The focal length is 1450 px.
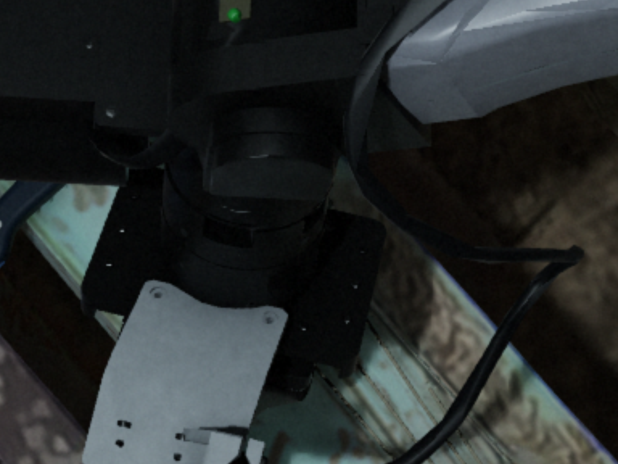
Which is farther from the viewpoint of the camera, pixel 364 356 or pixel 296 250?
pixel 364 356

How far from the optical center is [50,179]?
455 millimetres

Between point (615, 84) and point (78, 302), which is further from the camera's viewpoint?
point (78, 302)

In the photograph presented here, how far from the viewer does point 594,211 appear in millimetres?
1112

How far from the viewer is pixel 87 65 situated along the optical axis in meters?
0.420

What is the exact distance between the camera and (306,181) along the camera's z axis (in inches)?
15.29

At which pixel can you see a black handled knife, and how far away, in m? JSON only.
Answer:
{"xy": [23, 202], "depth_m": 0.660}

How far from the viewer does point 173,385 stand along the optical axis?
19.33 inches

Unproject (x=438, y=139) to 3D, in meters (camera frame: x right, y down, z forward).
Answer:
(0.099, -0.071, 1.107)

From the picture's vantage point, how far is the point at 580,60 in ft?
1.190

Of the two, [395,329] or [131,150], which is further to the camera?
[395,329]

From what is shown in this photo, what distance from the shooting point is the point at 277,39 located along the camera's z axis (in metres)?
0.361

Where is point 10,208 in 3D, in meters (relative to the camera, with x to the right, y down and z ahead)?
(-0.135, -0.011, 0.659)

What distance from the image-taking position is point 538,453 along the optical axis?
0.663m

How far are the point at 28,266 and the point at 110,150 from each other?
2.355ft

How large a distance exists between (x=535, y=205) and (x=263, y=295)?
2.074 ft

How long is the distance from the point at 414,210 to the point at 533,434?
17.54 inches

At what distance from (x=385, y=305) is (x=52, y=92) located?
0.958ft
